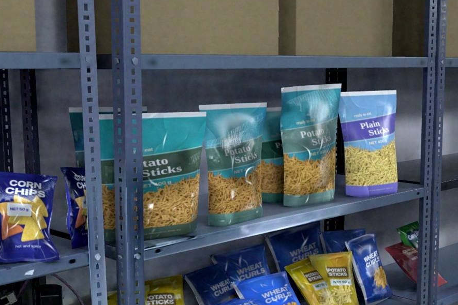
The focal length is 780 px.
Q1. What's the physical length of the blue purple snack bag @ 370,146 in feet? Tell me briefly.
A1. I'd say 1.0 ft.

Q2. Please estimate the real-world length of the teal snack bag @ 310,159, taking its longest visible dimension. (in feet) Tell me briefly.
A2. close to 1.0 ft

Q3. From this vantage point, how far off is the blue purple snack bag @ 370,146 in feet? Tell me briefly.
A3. The blue purple snack bag @ 370,146 sits about 7.1 ft away.

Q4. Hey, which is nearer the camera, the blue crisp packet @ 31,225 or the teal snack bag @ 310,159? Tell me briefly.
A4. The closer one is the blue crisp packet.

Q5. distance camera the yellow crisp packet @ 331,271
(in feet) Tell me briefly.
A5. It's 7.7 ft away.

